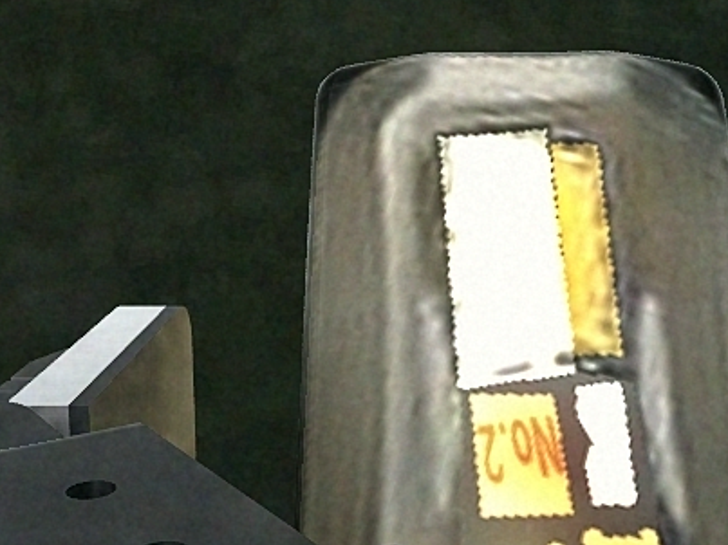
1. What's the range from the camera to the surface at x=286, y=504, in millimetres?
Approximately 154 mm.
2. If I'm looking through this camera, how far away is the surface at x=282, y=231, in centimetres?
Around 16.6 cm.
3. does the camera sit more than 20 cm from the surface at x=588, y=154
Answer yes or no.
no
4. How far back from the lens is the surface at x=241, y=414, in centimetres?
15.8 cm.
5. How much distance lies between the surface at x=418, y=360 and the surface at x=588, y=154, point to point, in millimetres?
Somewhere around 30 mm.
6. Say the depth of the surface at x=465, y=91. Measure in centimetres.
13.7 cm.
